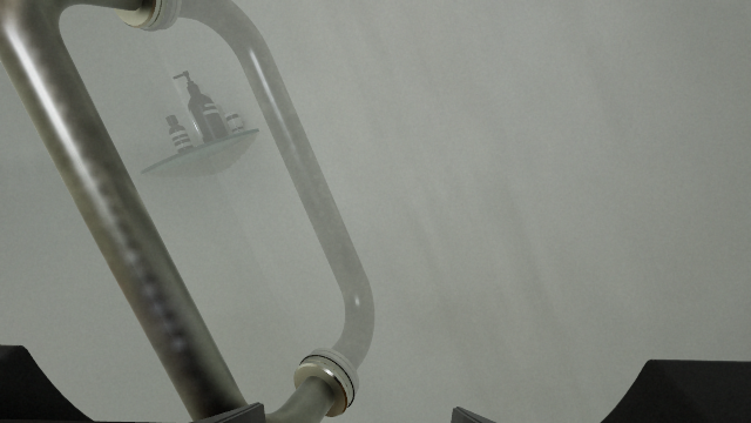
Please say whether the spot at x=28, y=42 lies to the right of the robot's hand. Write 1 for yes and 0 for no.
0
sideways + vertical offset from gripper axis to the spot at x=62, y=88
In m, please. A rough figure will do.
Left by 0.09 m; up by 0.12 m.
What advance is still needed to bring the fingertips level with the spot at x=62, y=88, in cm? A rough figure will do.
2 cm.
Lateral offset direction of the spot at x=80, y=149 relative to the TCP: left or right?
Left.
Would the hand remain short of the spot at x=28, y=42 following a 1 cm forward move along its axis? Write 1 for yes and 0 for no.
1
